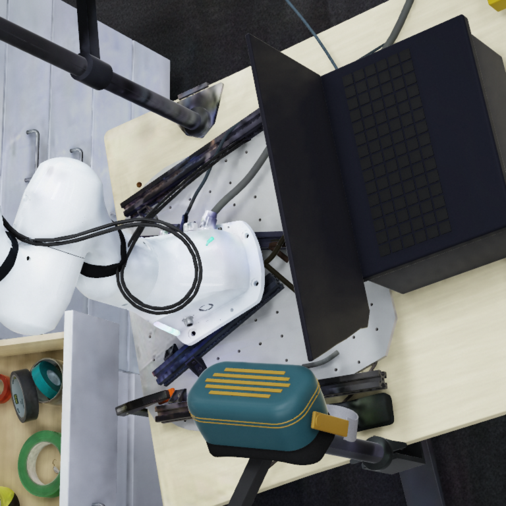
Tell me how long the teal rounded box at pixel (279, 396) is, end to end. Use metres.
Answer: 0.23
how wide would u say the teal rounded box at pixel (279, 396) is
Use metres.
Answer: 0.12
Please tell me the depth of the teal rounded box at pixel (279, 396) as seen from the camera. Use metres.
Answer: 1.97
